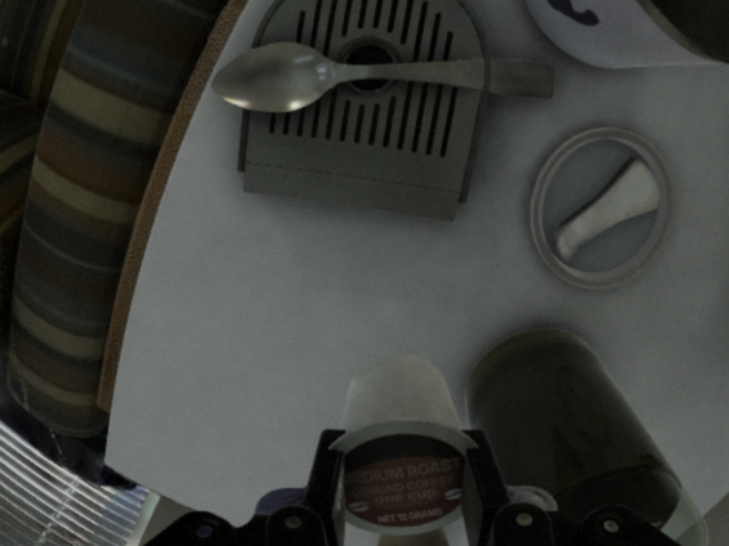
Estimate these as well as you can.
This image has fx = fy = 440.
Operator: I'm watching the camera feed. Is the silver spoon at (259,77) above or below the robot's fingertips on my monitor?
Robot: above
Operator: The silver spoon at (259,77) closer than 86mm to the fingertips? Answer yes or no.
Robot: no
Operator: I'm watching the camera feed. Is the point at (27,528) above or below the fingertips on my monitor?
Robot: below
